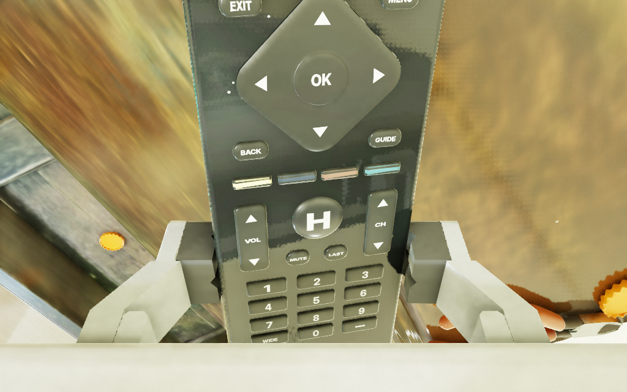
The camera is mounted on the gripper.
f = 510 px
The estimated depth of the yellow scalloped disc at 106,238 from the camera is 69.8 cm.
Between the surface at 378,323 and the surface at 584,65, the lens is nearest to the surface at 378,323.
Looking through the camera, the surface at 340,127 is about 11.5 cm away.
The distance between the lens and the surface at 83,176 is 45.5 cm.
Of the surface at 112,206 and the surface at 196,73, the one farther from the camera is the surface at 112,206.
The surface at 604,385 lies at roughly 9.4 cm from the camera.
